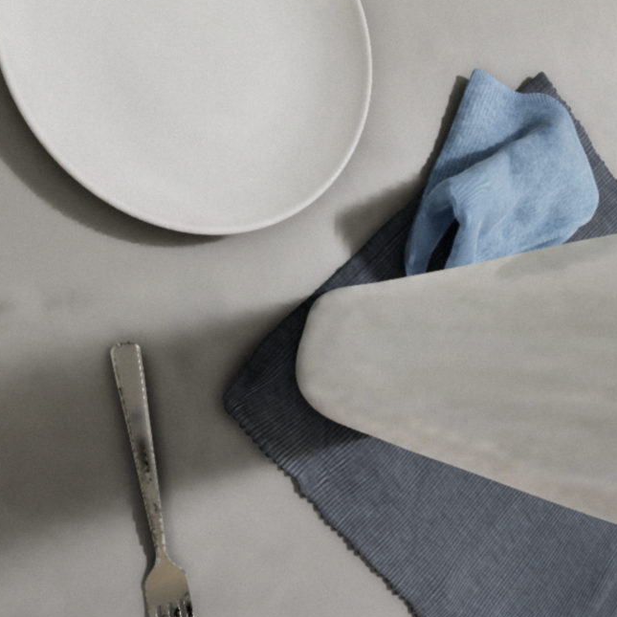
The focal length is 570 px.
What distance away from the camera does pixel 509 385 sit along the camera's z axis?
0.163m

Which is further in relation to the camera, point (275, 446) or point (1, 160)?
point (275, 446)

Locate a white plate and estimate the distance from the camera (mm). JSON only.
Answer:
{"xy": [159, 10], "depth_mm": 325}

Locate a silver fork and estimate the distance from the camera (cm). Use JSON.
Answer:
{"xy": [168, 576], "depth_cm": 31.9}

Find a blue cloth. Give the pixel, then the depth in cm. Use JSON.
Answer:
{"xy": [523, 201], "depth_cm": 37.2}

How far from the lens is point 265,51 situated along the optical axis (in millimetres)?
345

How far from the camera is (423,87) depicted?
396 millimetres

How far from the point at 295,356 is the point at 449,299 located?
0.146 m

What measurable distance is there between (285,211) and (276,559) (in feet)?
0.694

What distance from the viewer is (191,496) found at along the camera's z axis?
329 mm

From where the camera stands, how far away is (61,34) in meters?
0.307

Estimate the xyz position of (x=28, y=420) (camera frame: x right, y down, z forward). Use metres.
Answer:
(-0.149, 0.060, 0.302)

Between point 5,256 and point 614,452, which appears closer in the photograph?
point 614,452

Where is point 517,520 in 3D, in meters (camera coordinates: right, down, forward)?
(0.156, 0.158, 0.408)

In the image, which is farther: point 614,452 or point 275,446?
point 275,446

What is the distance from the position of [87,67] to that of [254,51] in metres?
0.091

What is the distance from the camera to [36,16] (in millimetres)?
301

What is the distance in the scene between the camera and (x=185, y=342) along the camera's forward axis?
0.333 meters

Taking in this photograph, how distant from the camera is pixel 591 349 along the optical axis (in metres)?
0.137

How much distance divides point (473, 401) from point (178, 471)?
8.11 inches

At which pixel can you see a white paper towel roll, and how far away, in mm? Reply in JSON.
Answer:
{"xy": [544, 407], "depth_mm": 150}
